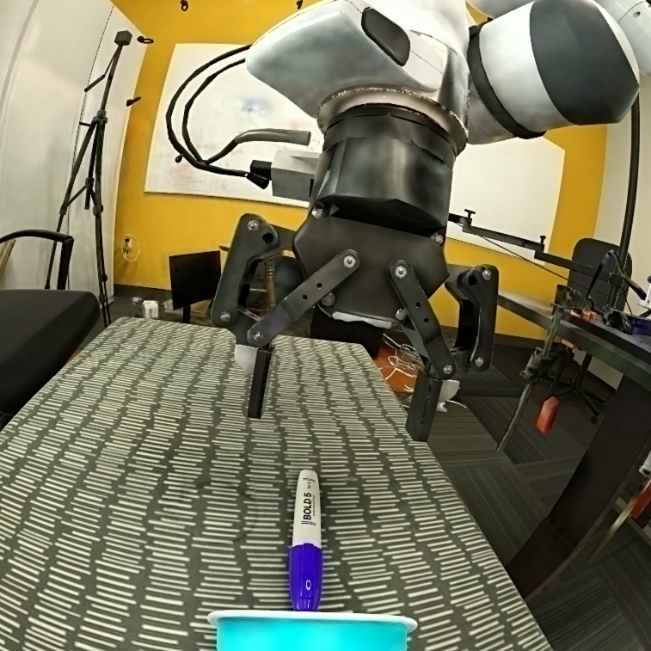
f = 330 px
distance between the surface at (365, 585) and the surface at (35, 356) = 69.3 cm
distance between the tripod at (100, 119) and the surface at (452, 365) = 156.1 cm
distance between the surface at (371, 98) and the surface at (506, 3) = 30.2 cm
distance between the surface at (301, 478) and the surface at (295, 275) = 192.3 cm
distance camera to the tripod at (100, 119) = 95.4 cm
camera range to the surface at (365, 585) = 17.5 cm
